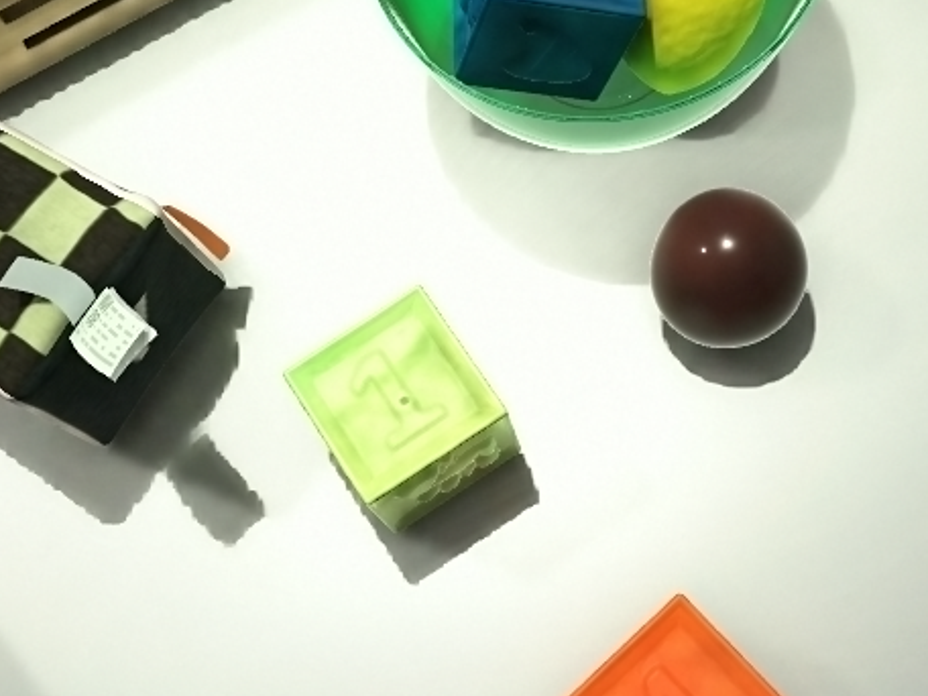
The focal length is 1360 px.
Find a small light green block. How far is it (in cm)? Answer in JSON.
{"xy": [383, 397], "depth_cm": 43.6}
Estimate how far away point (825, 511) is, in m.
0.464
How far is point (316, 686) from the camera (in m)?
0.465
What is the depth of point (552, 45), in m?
0.470
